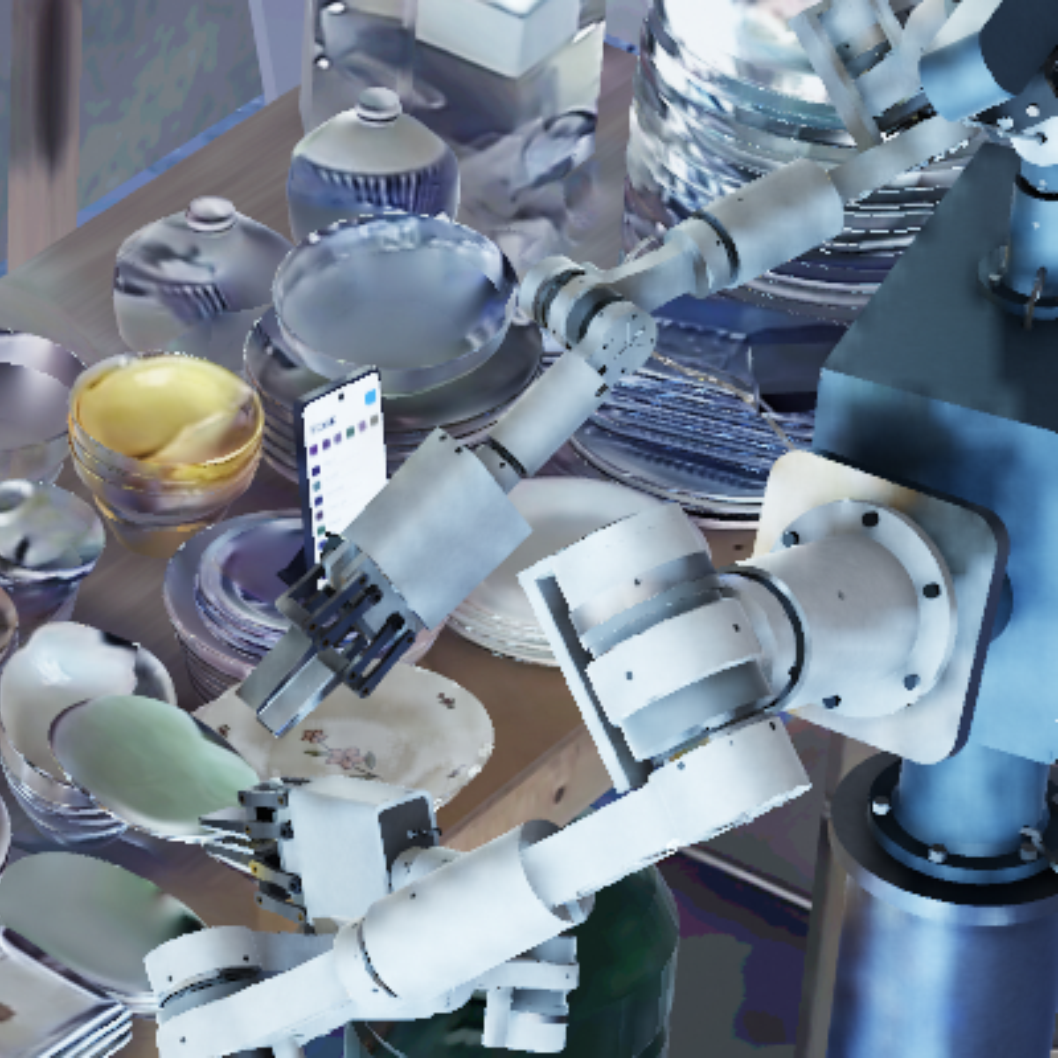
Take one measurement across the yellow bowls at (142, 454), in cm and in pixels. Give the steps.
Actual span ≈ 13.3 cm
Opposite edges: (72, 454), (261, 454)
Span in the image = 261 − 72 = 189 px
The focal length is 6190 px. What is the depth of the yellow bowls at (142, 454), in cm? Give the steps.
Depth = focal length × actual span ÷ span in the image = 6190 × 13.3 ÷ 189 = 435.6 cm
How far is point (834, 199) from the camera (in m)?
4.057
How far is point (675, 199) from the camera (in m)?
4.529
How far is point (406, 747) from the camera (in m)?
4.075
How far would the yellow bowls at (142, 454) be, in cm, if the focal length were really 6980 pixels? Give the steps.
Depth = focal length × actual span ÷ span in the image = 6980 × 13.3 ÷ 189 = 491.2 cm
